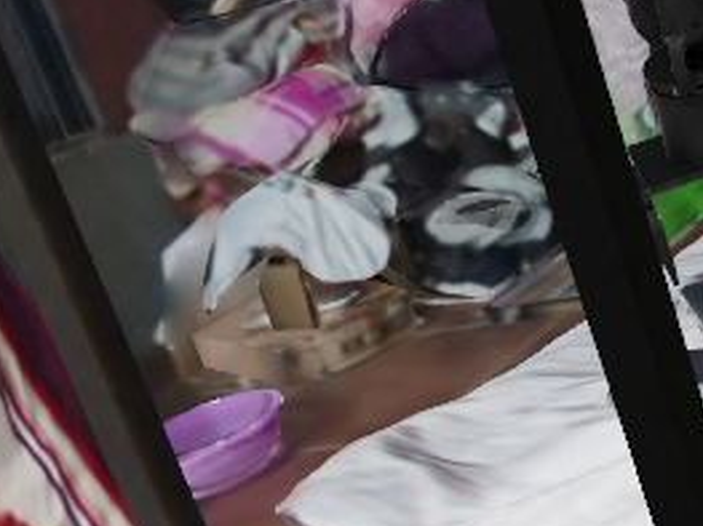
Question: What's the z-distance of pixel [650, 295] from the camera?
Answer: 51cm from the camera.

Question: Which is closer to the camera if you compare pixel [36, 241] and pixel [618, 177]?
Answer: Should be pixel [618, 177].

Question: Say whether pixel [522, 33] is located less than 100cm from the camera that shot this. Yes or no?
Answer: yes

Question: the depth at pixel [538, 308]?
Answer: I'd say 290cm.

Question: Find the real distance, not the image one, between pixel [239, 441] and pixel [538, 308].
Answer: Estimated: 74cm.

